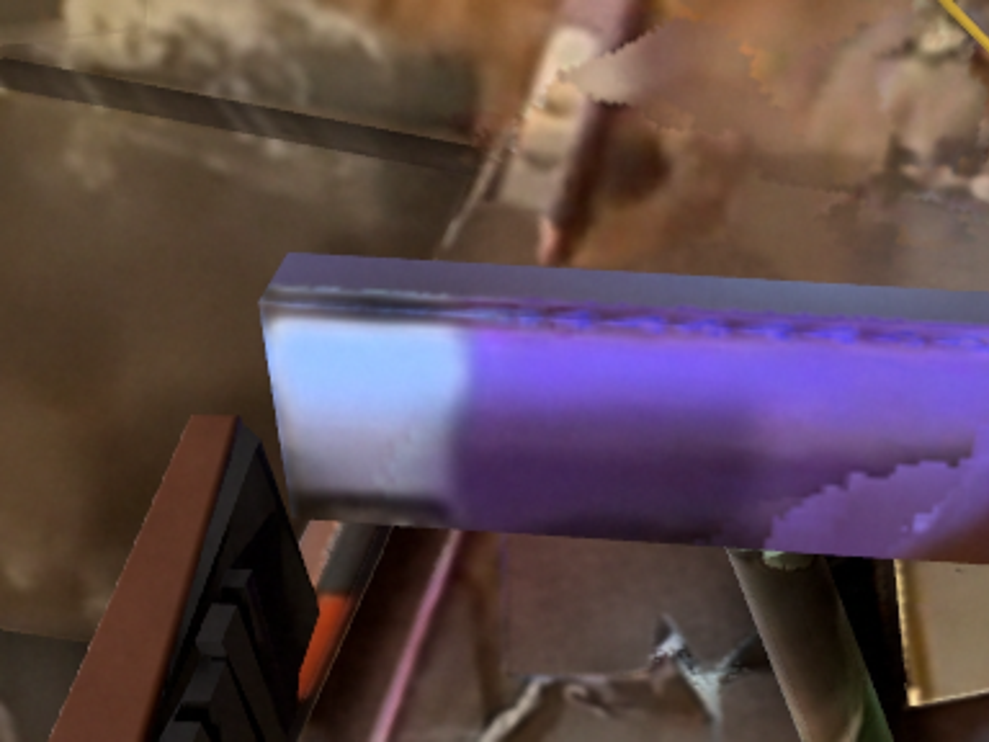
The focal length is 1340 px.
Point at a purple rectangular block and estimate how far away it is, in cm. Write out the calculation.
Pixel: (750, 449)
Endpoints: (650, 543), (666, 273)
Span in pixels = sqrt((666 - 650)^2 + (543 - 273)^2) = 270 px
Real span: about 2.4 cm
Depth = focal length * real span / span in pixels = 1340 * 2.4 / 270 = 11.9 cm
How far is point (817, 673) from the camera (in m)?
0.224
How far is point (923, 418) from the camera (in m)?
0.114
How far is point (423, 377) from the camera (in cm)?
11.2
